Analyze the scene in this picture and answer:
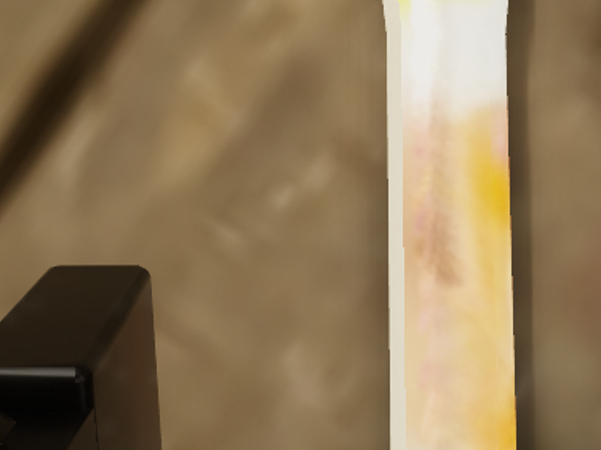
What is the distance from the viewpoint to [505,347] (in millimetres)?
138

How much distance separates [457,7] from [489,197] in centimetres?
2.0

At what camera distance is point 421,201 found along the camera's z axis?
0.137 meters

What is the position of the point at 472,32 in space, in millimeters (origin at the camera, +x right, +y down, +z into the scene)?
(18, -20, 138)

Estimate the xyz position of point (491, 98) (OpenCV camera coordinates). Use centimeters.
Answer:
(2.0, -1.4, 13.8)

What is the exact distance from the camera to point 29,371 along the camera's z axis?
77 millimetres

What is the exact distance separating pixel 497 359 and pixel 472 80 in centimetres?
3.0

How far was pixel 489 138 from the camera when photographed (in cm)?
13.8

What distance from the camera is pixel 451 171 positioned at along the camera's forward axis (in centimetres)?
13.7

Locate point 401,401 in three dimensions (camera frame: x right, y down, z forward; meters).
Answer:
(0.011, 0.019, 0.138)

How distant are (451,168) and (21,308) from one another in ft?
0.202

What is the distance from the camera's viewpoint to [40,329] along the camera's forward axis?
83mm

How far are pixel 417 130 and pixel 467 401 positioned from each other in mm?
29

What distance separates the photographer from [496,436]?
0.136m

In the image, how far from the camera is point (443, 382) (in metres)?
0.135

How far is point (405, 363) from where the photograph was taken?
138mm
